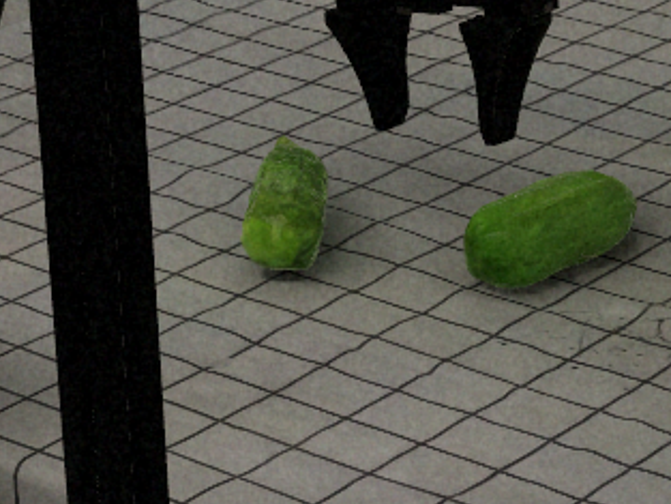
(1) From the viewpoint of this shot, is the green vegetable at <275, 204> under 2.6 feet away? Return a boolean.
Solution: false
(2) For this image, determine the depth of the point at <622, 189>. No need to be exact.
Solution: 5 feet
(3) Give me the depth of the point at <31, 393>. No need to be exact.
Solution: 5 feet
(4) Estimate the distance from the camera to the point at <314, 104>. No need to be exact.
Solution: 6 feet
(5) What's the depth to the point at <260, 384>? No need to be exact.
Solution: 5 feet
